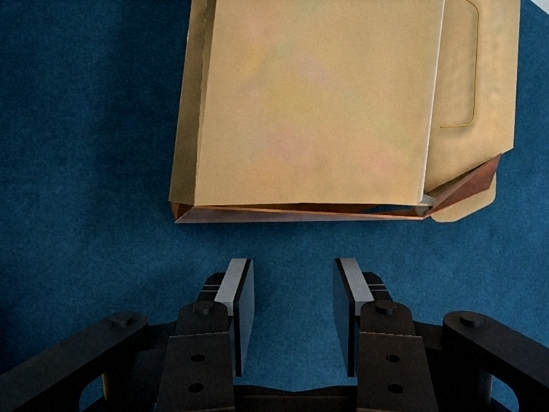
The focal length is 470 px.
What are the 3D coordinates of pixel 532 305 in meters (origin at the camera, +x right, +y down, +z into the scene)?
(0.134, 0.051, 0.243)

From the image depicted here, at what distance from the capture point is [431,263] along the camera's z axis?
22.9 centimetres

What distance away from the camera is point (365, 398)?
73 mm

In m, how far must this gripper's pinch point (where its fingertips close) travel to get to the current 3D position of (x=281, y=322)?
0.06

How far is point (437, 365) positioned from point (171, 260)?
12.2 cm

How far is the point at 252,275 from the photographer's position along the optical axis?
0.16 m

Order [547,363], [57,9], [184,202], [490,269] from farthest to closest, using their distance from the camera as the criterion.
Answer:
1. [490,269]
2. [57,9]
3. [184,202]
4. [547,363]

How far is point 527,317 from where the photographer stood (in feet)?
0.79

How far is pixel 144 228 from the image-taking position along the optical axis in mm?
195

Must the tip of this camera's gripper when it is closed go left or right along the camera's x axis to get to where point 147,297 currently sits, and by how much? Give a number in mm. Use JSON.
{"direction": "left", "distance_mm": 59}

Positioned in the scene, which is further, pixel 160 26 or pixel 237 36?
pixel 160 26

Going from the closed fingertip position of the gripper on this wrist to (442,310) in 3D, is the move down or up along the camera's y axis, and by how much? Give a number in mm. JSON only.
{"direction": "down", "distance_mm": 22}

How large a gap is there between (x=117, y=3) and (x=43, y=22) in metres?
0.03

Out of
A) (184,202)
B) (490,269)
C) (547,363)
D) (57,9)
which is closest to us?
(547,363)

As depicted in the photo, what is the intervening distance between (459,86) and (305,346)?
12.8 centimetres

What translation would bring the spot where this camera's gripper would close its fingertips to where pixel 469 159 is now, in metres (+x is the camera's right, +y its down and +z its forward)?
(0.071, -0.047, 0.031)

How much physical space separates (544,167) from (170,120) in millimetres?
198

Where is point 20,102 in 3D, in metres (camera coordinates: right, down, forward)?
(-0.102, -0.041, 0.187)

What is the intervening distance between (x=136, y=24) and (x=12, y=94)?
58 millimetres

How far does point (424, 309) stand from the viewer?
0.742 feet

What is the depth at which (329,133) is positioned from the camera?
12.7cm

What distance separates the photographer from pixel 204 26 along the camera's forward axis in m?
0.12

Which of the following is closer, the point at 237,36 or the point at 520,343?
the point at 520,343

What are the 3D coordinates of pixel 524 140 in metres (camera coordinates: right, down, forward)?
(0.134, -0.035, 0.250)

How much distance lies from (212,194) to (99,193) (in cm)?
9.3

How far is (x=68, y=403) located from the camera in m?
0.09

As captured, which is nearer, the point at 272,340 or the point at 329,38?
the point at 329,38
